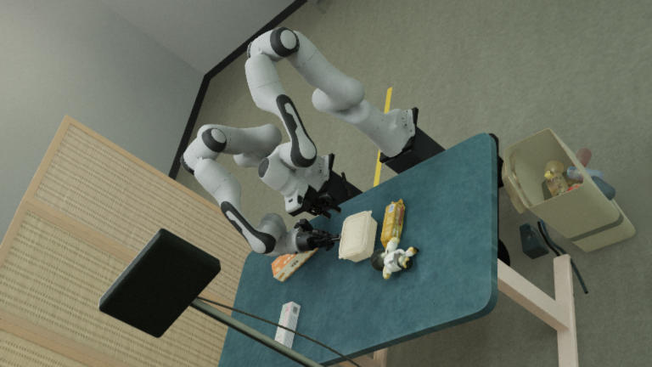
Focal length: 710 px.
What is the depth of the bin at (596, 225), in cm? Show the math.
Real size ≈ 51.4 cm
Edge pixels: (533, 135), (591, 251)
Apparent size = sqrt((591 - 533)^2 + (251 - 135)^2) = 130 px
Depth = focal length * real size / apparent size = 710 * 51.4 / 130 = 280.7 cm
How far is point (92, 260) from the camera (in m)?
3.208
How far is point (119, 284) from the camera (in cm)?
142.6
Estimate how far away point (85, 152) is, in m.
3.394
